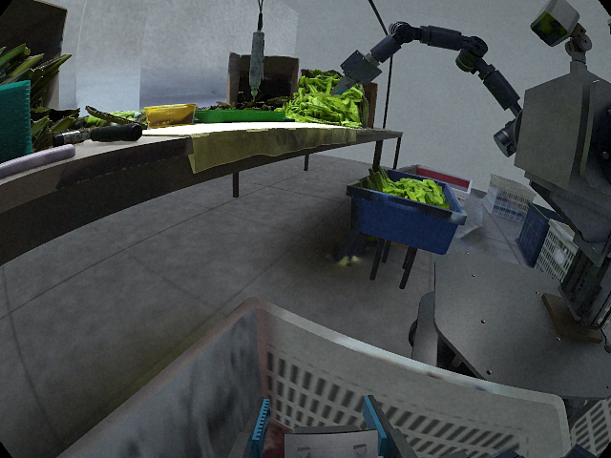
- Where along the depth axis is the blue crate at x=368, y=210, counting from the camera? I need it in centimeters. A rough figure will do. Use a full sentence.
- The depth of the blue crate at x=368, y=210 is 90 cm.
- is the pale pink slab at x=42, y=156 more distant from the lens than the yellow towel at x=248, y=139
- No.
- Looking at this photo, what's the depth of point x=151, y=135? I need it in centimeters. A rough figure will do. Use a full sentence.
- Relative to the camera, point x=151, y=135 sits at a depth of 28 cm.
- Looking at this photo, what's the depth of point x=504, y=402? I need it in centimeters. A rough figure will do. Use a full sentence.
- The range from the camera to point x=504, y=402 is 25 cm.
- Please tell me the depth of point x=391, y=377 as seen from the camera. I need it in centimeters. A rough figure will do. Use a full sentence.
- Along the camera's viewing axis, point x=391, y=377 is 33 cm out.
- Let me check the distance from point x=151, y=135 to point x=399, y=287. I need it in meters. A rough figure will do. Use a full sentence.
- Point x=151, y=135 and point x=399, y=287 sit about 1.20 m from each other.
